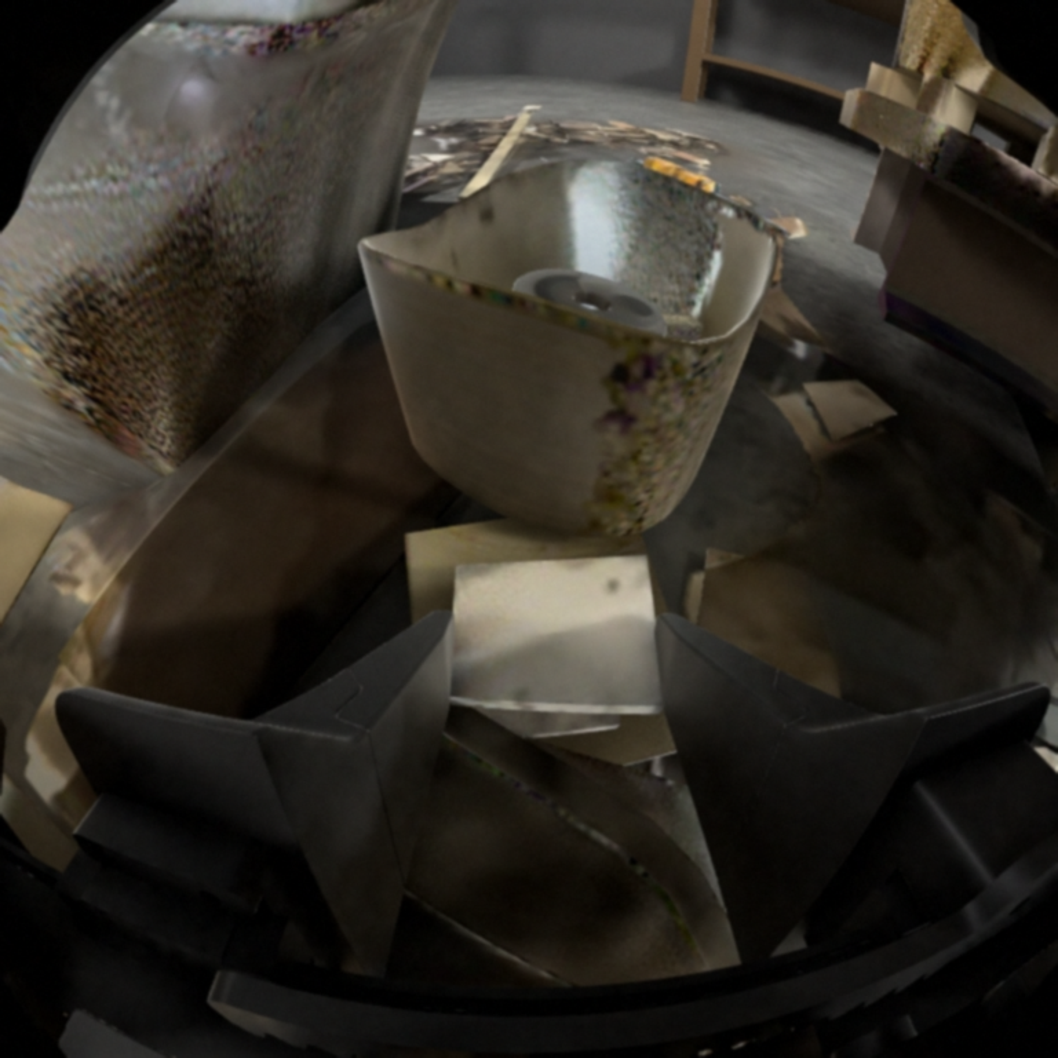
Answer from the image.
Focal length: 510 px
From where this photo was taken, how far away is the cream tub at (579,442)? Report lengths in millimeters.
Approximately 114 mm.
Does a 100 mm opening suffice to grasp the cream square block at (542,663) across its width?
yes
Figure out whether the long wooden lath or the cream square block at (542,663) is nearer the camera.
The cream square block is closer to the camera.
